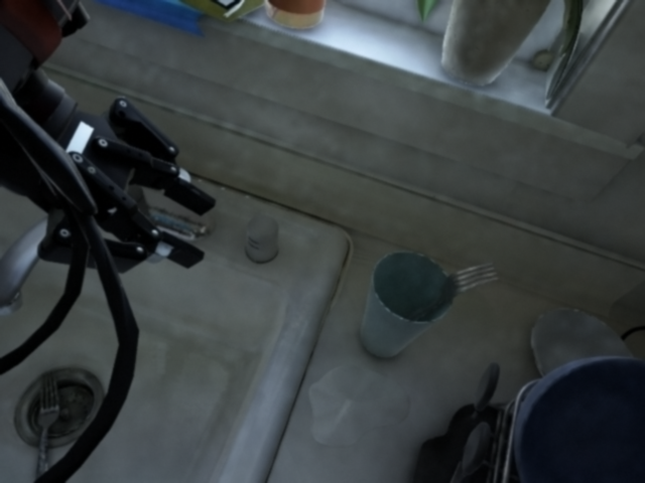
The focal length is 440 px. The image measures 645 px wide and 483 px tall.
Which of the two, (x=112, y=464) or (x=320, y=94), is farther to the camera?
(x=112, y=464)

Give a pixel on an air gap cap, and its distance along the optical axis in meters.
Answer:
(261, 245), 0.567 meters

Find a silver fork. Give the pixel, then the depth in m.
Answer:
[46,417], 0.636 m

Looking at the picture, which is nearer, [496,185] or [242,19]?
[242,19]

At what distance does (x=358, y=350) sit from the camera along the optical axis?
55.3 cm

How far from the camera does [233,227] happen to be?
0.627 metres

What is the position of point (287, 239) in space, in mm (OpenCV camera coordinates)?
(-49, -2, 628)

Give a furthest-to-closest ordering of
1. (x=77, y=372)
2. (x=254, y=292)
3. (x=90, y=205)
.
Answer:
1. (x=77, y=372)
2. (x=254, y=292)
3. (x=90, y=205)

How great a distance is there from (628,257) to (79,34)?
0.775 meters

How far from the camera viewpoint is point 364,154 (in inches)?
23.59

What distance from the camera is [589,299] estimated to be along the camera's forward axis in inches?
25.54

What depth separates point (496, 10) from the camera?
39.2 cm

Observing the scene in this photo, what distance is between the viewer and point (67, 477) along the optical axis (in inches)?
4.94

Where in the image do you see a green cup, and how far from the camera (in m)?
(407, 278), 0.523 m

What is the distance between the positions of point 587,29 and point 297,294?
419mm

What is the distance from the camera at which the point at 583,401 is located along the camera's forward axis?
0.425 m

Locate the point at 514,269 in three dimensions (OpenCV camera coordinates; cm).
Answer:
(28.3, 4.1, 65.4)

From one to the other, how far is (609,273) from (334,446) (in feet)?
1.434

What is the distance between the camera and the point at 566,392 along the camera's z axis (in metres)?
0.428

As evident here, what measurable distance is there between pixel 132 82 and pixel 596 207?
0.643 m
